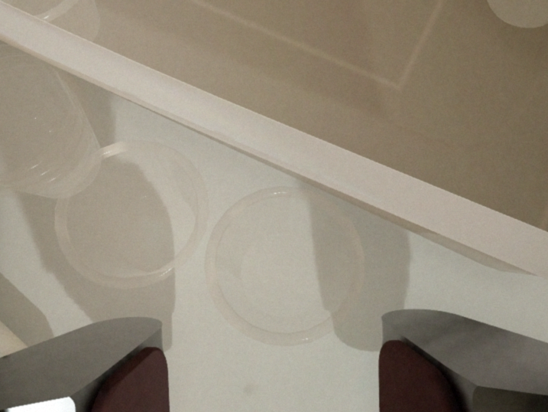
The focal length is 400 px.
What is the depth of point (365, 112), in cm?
15.6
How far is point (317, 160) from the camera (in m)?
0.084
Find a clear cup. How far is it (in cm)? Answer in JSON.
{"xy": [117, 205], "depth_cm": 14.4}
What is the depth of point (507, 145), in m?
0.151
